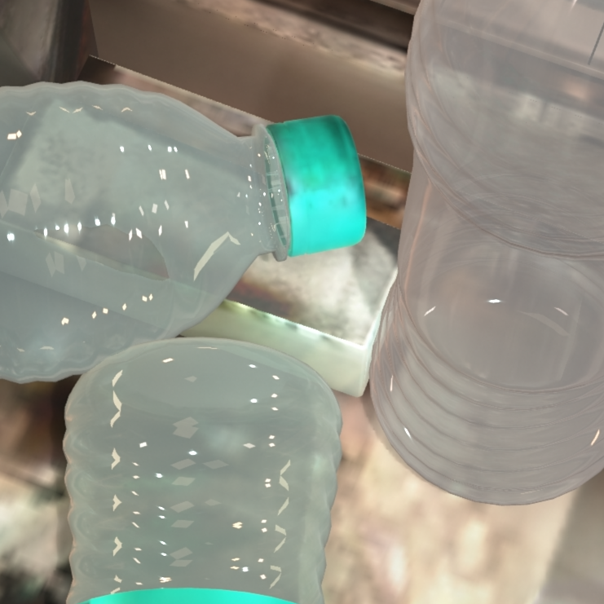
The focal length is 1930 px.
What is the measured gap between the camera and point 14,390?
0.480 meters

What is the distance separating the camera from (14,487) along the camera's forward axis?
0.468 meters

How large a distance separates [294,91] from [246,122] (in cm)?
1.5

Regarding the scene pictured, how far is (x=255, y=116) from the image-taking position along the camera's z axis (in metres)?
0.521

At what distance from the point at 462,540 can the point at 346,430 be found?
0.040 meters

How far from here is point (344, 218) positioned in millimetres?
433

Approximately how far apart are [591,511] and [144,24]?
17.6 cm

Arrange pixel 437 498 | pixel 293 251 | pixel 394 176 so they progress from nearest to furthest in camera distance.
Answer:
1. pixel 293 251
2. pixel 437 498
3. pixel 394 176

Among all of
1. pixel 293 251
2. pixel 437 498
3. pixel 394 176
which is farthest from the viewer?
pixel 394 176

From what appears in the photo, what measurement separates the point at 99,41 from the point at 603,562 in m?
0.200

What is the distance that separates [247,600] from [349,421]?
91 millimetres

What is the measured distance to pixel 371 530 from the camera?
18.31 inches

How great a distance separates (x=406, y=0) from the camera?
1.595ft

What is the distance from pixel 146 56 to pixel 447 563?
0.168 m

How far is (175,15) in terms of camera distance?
0.510 meters

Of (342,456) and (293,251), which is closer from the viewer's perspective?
(293,251)

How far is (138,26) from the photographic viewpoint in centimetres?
52.2

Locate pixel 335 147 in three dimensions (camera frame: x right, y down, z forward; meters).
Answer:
(0.007, -0.034, 0.431)

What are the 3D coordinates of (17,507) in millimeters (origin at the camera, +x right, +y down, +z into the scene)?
(-69, 50, 466)

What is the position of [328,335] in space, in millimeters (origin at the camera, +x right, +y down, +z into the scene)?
(6, 8, 457)

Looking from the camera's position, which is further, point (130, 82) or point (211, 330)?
point (130, 82)

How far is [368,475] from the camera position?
472 mm
